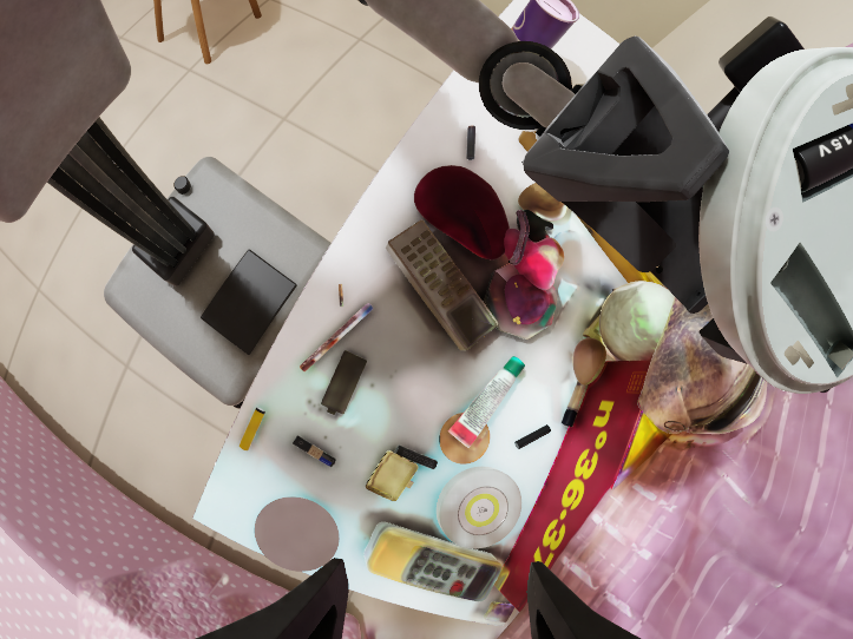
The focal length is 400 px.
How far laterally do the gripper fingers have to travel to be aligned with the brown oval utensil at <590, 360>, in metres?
0.157 m to the right
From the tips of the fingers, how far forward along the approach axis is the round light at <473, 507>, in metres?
approximately 0.246 m
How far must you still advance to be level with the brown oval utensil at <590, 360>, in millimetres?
approximately 321 mm
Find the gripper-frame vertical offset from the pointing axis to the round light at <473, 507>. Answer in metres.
0.164 m down
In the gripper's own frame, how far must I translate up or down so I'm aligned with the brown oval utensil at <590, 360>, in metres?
0.030 m down
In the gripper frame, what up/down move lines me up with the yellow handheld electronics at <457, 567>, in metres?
0.222 m down
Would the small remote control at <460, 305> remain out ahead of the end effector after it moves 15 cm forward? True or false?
true
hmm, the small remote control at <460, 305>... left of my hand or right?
right
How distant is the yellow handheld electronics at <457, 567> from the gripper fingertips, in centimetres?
approximately 30.9 cm
